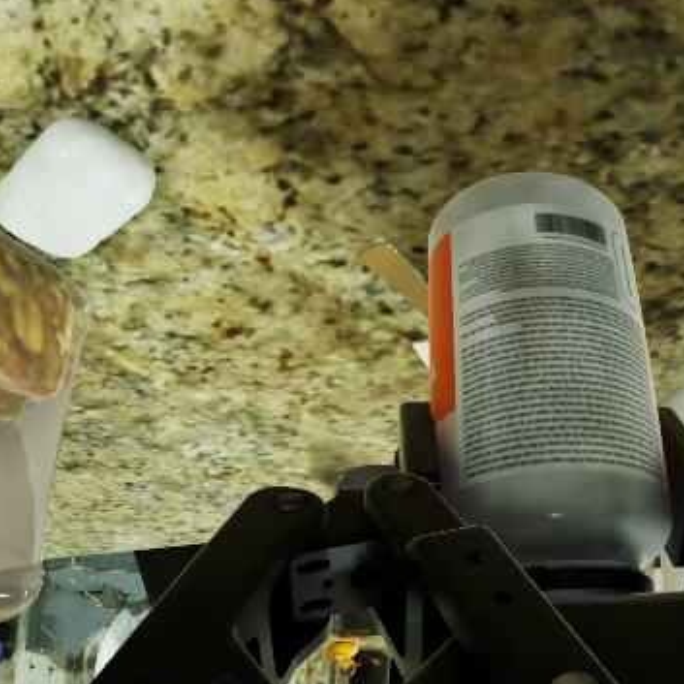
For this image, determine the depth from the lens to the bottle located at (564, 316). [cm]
approximately 14.4 centimetres
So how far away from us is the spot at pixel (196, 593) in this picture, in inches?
approximately 3.8 inches
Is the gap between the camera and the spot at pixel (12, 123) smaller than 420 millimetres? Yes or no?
yes
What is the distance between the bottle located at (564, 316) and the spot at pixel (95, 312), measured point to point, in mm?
approximately 247 millimetres
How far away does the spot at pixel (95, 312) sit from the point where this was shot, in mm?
approximately 335 millimetres
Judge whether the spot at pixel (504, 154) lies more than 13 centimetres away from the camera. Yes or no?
yes
